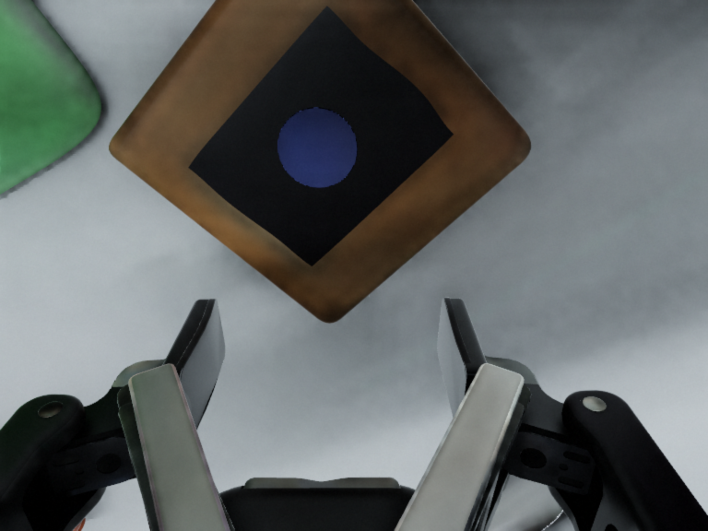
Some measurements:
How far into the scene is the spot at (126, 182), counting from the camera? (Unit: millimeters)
About 192 mm.
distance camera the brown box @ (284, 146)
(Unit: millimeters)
Roughly 143 mm from the viewpoint.
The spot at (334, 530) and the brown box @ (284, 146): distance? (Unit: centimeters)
Around 9.6 cm.
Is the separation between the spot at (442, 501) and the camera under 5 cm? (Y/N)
N.
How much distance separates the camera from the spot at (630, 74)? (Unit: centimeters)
I'd say 17.3 cm.
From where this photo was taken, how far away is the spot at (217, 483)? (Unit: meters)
Around 0.268 m.
